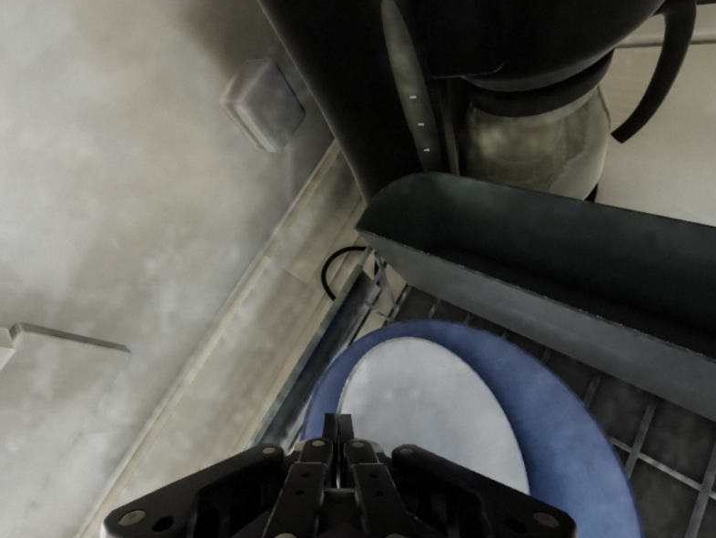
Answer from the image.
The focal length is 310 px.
The picture puts the surface at (56,13) at a depth of 16.3 cm.
The picture puts the surface at (667,39) at a depth of 22.1 cm.
The picture puts the surface at (225,386) at a depth of 35.2 cm.
The picture puts the surface at (578,36) at a depth of 14.8 cm.
The picture puts the surface at (683,404) at a depth of 21.0 cm.
The picture puts the surface at (240,501) at a depth of 11.3 cm.
The distance separating the surface at (56,13) and the surface at (667,39) is roughly 38.6 cm.
Looking through the camera, the surface at (123,537) is about 7.7 cm away.
